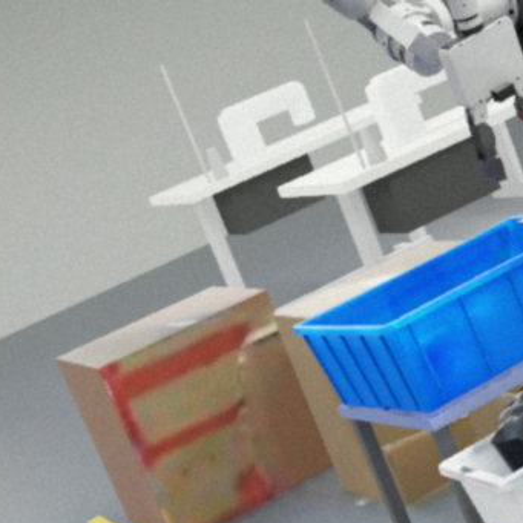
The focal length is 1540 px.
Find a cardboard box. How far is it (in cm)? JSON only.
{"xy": [217, 342], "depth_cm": 477.1}
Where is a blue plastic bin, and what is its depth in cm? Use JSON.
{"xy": [520, 290], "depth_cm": 298.5}
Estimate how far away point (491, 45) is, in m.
2.917
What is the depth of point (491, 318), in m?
2.955
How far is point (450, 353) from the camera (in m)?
2.912
